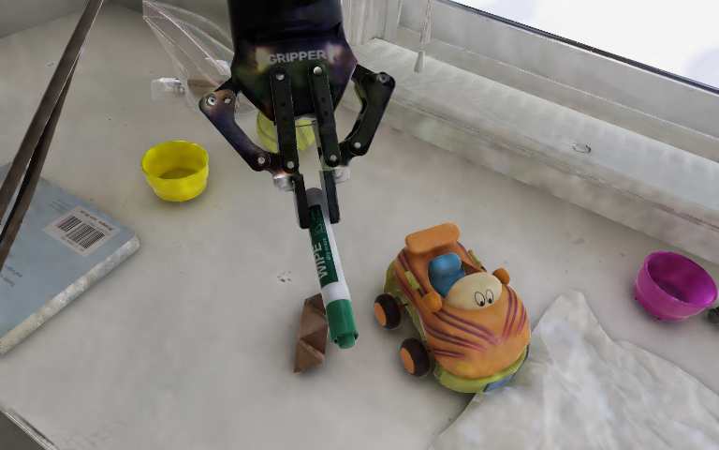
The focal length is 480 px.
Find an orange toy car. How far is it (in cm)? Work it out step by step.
Position in the image: (464, 318)
Edge pixels: (407, 235), (495, 389)
Apparent size = sqrt((495 - 407)**2 + (389 - 235)**2) = 177 px
Actual size ~ 12.5 cm
Depth = focal length * actual size / apparent size = 480 * 12.5 / 177 = 33.9 cm
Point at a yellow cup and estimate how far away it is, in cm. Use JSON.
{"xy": [187, 170], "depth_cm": 47.6}
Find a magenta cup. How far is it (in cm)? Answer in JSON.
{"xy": [667, 292], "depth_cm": 43.2}
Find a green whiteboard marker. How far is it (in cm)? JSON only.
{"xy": [317, 236], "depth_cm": 32.4}
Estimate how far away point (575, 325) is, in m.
0.39
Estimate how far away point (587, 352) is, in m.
0.38
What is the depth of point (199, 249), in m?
0.41
